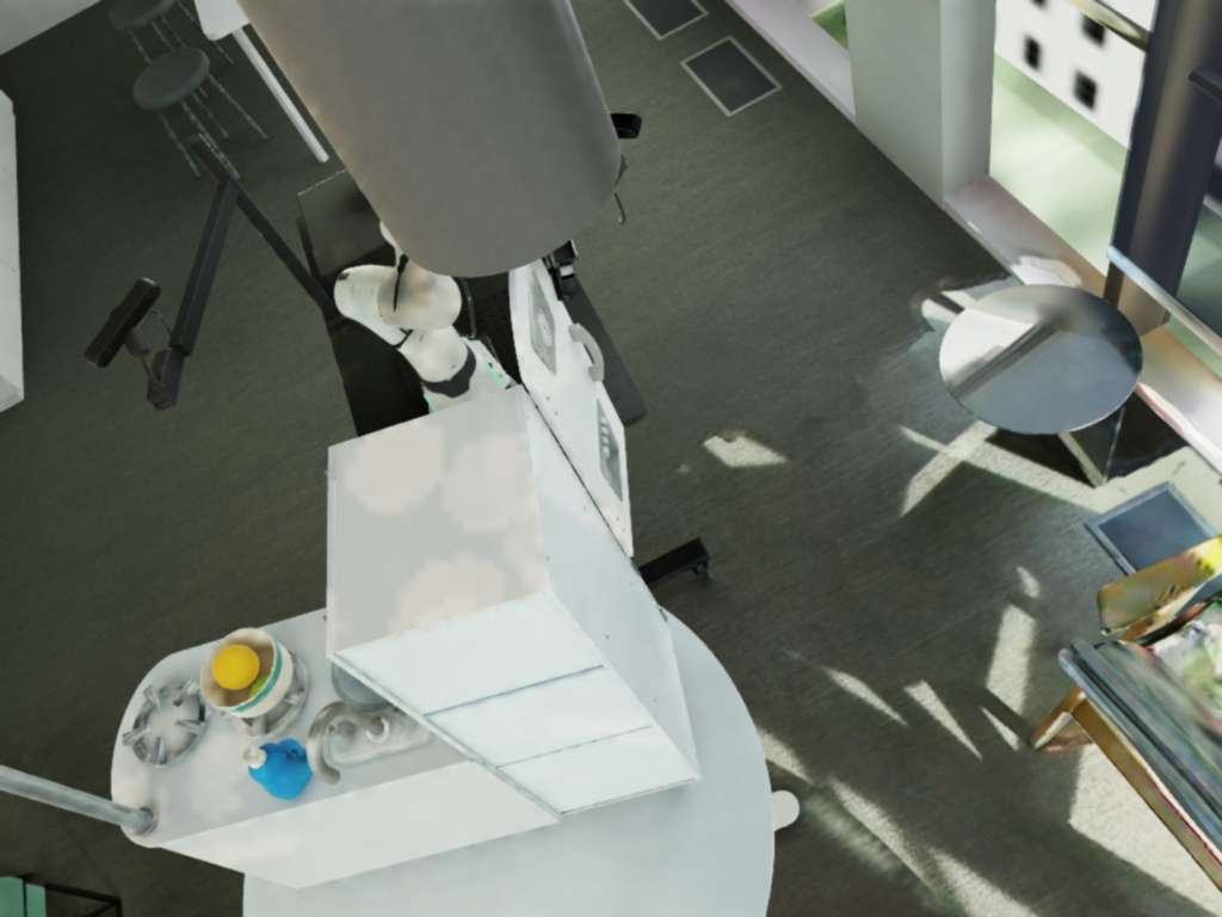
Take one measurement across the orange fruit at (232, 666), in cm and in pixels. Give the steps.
True size ≈ 6.5 cm
Edges: (212, 666), (258, 666)
Size in the image = 258 - 212 = 46 px
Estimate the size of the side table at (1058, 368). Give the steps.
True size ≈ 44.2 cm
Edges: (958, 315), (1123, 402)
Size in the image = sqrt((1123 - 958)^2 + (402 - 315)^2) = 187 px
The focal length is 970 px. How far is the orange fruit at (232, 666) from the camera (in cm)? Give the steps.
Distance from the camera = focal length * true size / size in the image = 970 * 6.5 / 46 = 137.1 cm
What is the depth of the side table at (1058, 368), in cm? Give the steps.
Distance from the camera = focal length * true size / size in the image = 970 * 44.2 / 187 = 229.3 cm
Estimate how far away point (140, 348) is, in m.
1.674
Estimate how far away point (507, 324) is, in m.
2.194
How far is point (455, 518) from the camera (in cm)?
107.7
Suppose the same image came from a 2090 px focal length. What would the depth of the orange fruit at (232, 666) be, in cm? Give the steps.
Distance from the camera = focal length * true size / size in the image = 2090 * 6.5 / 46 = 295.3 cm
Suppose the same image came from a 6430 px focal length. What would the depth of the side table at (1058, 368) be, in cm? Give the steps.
Distance from the camera = focal length * true size / size in the image = 6430 * 44.2 / 187 = 1519.8 cm
